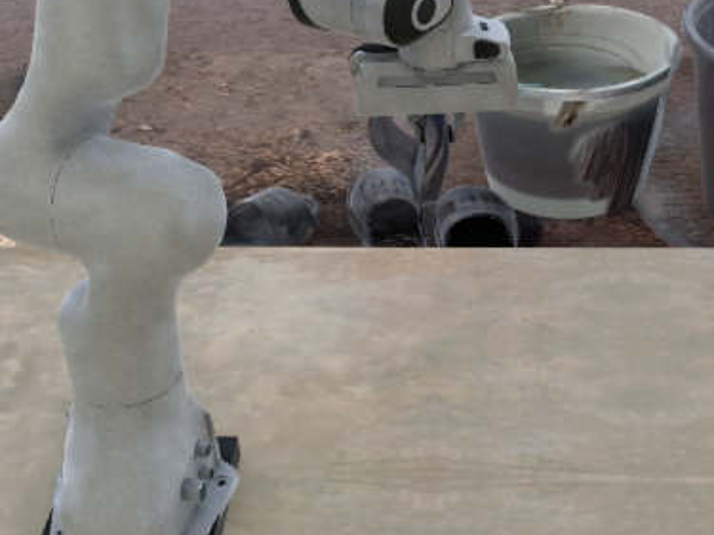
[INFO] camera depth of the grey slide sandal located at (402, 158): 169.6 cm
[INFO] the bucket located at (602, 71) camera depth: 203.6 cm
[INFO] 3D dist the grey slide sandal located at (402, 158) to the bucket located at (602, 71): 50.0 cm
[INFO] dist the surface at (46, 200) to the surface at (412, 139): 76.6 cm
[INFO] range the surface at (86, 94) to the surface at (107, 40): 5.3 cm
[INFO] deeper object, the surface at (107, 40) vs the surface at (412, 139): The surface at (412, 139)
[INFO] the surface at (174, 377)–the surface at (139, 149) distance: 24.0 cm
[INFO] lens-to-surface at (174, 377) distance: 119.5 cm
